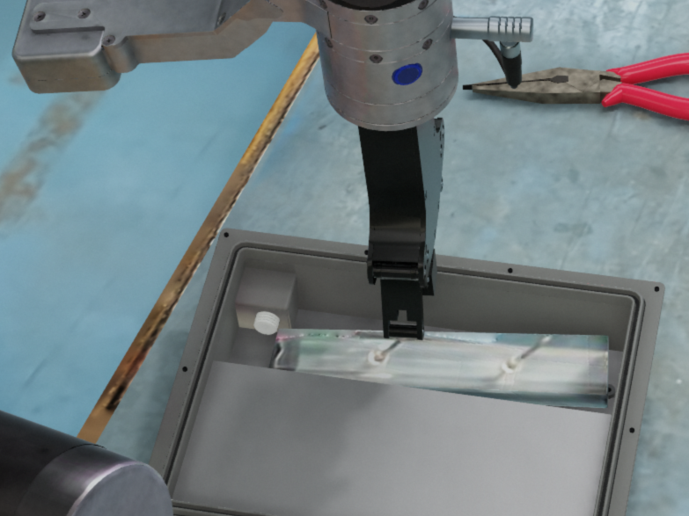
The depth of the point at (230, 8) is 1.0 metres.
The real-world distance between the point at (230, 8) and the point at (289, 293) is approximately 0.2 metres.
The red handled pliers located at (556, 83) has a depth from the camera of 1.3 metres.
From where the picture was taken, the table located at (194, 255) is about 1.3 metres away.
The distance from the camera to the point at (138, 346) is 1.2 metres.
